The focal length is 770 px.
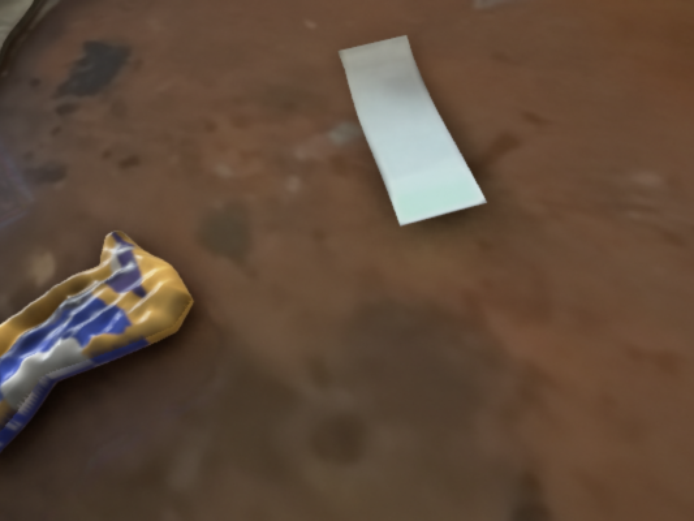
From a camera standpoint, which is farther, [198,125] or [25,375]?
[198,125]

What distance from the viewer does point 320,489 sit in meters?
0.179

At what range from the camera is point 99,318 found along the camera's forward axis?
0.200 m

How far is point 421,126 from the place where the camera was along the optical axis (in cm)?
22.5

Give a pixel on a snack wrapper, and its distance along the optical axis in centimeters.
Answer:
(125, 288), 20.8 centimeters

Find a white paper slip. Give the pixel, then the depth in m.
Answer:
[422,176], 0.209 m

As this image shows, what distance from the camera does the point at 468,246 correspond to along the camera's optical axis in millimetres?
205

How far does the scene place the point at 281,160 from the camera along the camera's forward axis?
0.234 meters

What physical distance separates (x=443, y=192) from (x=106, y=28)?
0.156 m

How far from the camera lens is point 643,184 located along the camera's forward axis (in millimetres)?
205

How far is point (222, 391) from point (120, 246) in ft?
0.178

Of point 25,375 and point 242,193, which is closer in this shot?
point 25,375

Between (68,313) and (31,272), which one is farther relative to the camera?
(31,272)

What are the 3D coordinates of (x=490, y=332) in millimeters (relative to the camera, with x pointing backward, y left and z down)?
(-191, -36, 18)

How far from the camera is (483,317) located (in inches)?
7.63

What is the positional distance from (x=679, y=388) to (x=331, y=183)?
0.360 ft

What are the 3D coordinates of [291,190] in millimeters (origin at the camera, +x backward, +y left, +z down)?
(-228, 17, -21)

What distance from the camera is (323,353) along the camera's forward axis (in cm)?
19.7

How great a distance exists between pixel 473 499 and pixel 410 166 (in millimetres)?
91
